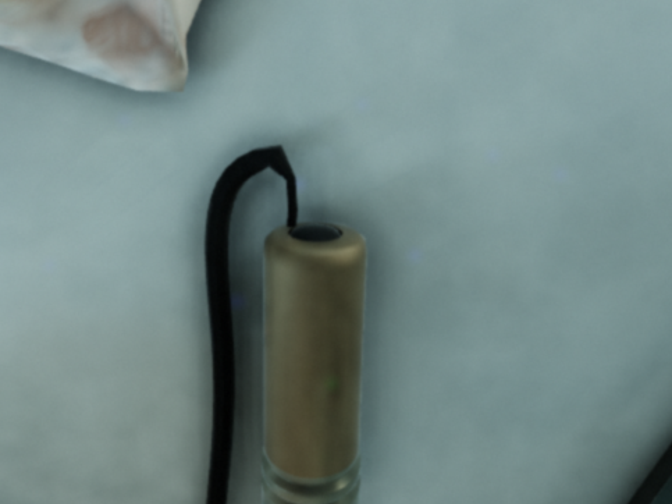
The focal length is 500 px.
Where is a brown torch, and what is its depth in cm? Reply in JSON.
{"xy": [298, 273], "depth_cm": 10.8}
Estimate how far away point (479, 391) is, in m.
0.144
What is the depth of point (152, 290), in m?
0.136
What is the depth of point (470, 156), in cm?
12.8
